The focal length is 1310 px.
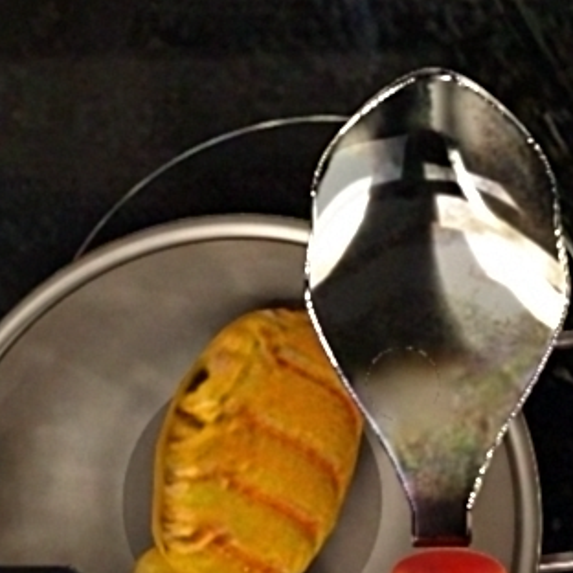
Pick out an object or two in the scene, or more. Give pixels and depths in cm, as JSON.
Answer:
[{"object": "plush toy", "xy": [224, 494], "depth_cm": 21.7}, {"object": "red handled utensil", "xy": [452, 272], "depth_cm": 15.9}]

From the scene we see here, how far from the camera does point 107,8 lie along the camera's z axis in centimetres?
24.5

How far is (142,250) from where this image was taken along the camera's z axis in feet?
0.70

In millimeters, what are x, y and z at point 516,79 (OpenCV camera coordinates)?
(42, -38, 235)

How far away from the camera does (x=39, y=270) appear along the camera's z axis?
0.25 metres

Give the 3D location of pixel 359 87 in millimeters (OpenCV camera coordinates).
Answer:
(13, -37, 239)

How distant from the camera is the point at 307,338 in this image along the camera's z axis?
0.22 m

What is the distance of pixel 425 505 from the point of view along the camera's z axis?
157 mm

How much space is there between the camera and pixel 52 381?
23.3cm

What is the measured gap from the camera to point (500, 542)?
21.4 centimetres

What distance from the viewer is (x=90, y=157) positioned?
0.24 meters

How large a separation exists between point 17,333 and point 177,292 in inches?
1.13
